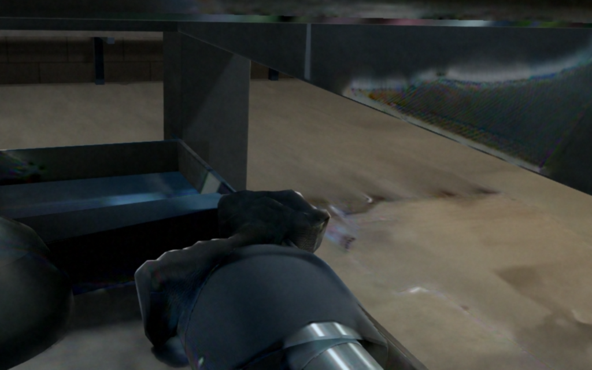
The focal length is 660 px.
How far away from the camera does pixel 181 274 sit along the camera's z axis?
464 millimetres

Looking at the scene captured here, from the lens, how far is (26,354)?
462mm

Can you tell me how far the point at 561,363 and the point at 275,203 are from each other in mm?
1337

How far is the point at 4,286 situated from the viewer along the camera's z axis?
45.7 centimetres

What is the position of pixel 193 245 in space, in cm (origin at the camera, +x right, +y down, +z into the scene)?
(-7.7, 4.6, 49.4)

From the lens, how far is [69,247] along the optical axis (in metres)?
0.540

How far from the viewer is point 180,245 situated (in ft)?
1.997

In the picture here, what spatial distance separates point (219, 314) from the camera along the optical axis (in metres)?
0.455

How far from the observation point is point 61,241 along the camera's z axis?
0.535 meters

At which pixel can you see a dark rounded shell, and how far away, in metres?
(279,289), 0.467 metres

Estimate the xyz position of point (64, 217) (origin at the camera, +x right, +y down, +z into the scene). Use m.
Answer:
(-0.205, 0.028, 0.580)

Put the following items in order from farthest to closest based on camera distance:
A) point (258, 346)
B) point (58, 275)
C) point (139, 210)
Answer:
point (139, 210) > point (58, 275) > point (258, 346)

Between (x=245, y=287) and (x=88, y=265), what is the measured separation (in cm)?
16.3

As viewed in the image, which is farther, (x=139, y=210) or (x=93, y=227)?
(x=139, y=210)

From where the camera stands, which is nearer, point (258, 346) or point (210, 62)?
point (258, 346)

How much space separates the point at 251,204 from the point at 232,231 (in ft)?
0.179

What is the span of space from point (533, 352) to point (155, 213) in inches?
54.44

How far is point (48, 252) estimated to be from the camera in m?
0.514
